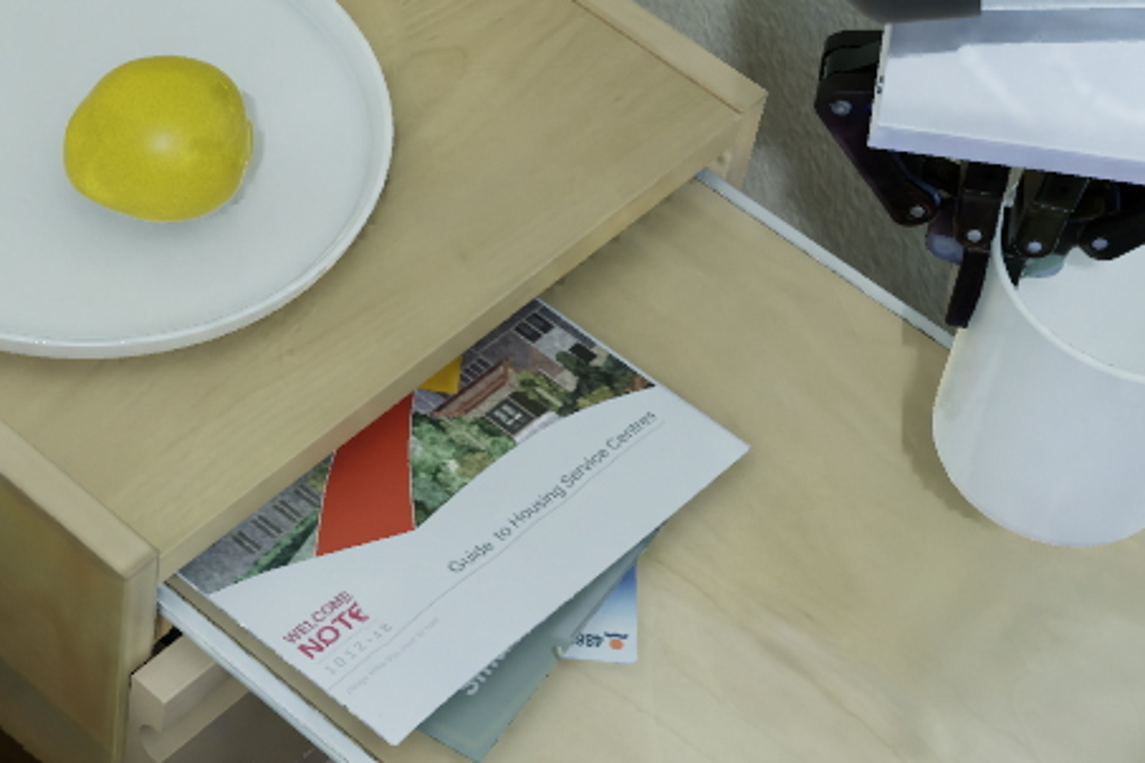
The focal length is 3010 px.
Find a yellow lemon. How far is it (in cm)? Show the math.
Position in the image: (195, 117)
Edge pixels: (63, 138), (255, 138)
Size in the image = 255 - 63 = 192 px
Real size ≈ 7.7 cm
Depth = focal length · real size / size in the image = 3010 · 7.7 / 192 = 120.7 cm
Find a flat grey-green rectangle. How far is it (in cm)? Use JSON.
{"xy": [529, 665], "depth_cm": 114.9}
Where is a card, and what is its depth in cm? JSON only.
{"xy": [605, 637], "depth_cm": 116.5}
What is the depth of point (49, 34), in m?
1.302
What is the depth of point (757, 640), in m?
1.173
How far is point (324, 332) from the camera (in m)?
1.214
